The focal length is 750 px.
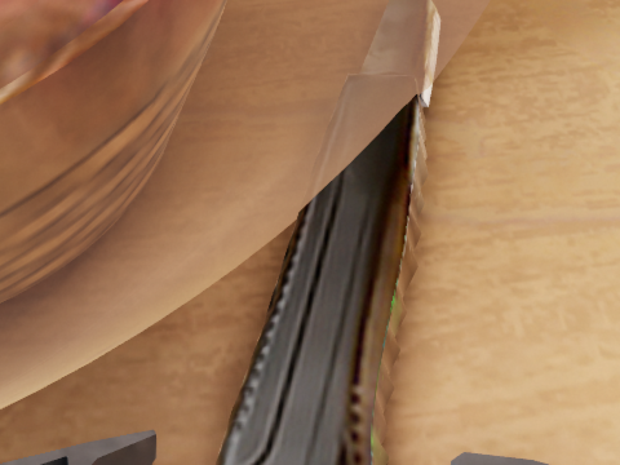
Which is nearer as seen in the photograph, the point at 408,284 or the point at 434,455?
the point at 434,455

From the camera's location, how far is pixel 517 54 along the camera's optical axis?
22.0 centimetres

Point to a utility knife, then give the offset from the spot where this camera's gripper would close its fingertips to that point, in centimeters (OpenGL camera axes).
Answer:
(295, 393), offset (-0.1, 0.9, -3.2)

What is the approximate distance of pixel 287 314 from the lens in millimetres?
158

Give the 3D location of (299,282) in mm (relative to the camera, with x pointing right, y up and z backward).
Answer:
(-2, -11, -163)

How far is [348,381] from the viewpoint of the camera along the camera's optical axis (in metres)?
0.150

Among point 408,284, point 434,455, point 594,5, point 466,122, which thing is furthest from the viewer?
point 594,5

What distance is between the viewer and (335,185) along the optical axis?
176 millimetres

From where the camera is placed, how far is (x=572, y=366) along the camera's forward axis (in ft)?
0.549

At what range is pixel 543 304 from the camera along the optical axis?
0.176m

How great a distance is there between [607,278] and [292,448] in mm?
88

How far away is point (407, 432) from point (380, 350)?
19mm

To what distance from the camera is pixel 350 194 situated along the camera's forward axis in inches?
6.88

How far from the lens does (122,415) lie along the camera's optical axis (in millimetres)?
162

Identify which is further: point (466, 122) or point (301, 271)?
point (466, 122)

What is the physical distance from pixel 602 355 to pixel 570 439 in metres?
0.022

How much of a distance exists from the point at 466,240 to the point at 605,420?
51 mm

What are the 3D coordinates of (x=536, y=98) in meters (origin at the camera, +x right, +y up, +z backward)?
(0.063, 0.037, -0.211)
